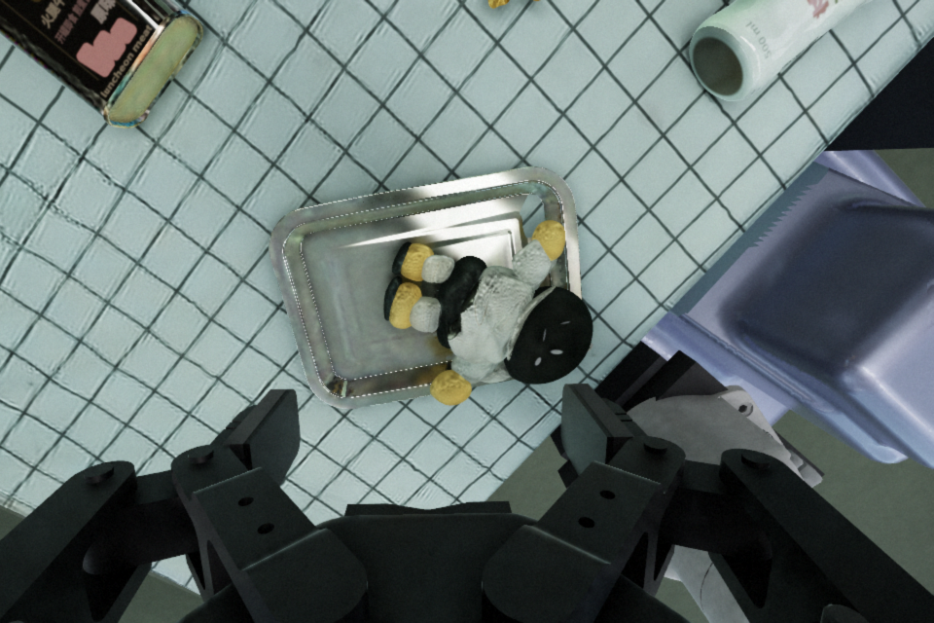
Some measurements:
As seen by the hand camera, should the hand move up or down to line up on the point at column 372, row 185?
Up.
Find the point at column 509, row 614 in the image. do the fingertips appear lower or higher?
Higher.
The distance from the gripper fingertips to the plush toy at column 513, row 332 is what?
20.2 centimetres.
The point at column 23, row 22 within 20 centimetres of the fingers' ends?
No.
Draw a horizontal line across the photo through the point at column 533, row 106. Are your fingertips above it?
No.
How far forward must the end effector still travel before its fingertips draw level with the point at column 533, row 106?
24.3 centimetres.
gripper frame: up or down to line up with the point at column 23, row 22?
Up.
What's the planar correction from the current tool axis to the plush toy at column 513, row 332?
Right: 6.2 centimetres, then down: 2.8 centimetres.
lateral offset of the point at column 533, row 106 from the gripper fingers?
Right: 8.1 centimetres.
